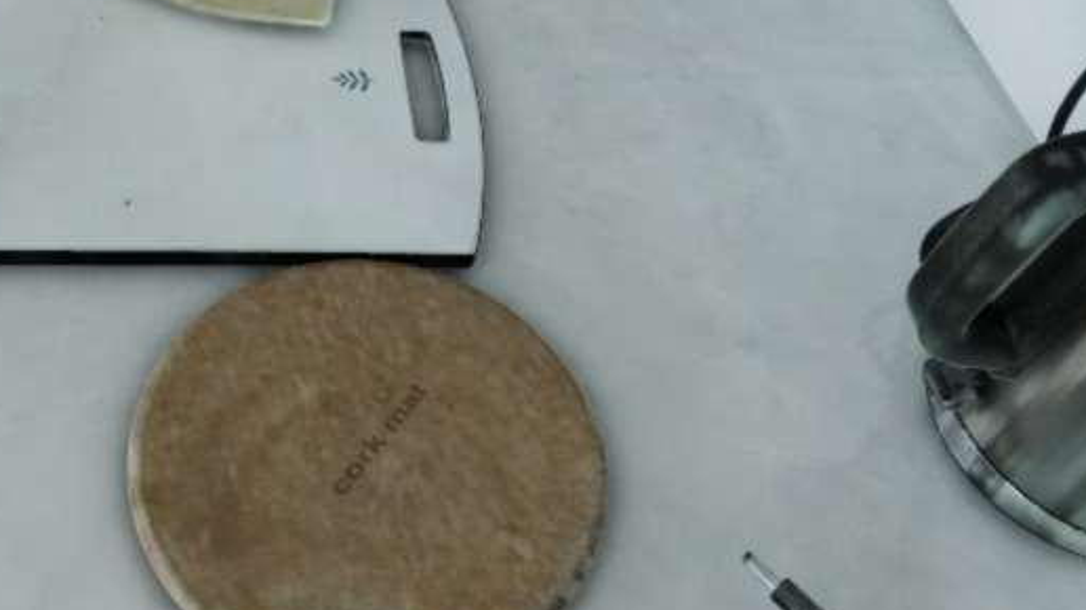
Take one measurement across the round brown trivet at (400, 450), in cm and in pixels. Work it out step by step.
Physical size ~ 18.2 cm
Edge pixels: (128, 450), (603, 450)
Apparent size = 603 - 128 = 475 px
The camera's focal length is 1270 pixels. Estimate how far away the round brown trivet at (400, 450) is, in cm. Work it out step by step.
Distance from the camera = focal length * physical size / apparent size = 1270 * 18.2 / 475 = 48.7 cm
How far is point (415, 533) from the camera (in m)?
0.469
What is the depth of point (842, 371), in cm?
57.8
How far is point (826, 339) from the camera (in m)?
0.589
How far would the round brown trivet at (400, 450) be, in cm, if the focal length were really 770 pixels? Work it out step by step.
Distance from the camera = focal length * physical size / apparent size = 770 * 18.2 / 475 = 29.5 cm
